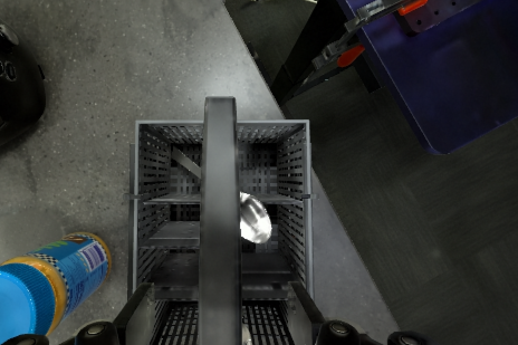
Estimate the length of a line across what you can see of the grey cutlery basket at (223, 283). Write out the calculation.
Actual size ≈ 15.4 cm
Edge pixels: (128, 224), (312, 224)
Size in the image = 312 - 128 = 184 px
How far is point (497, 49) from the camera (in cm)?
34.4
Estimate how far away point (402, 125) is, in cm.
131.1
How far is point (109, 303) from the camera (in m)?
0.33
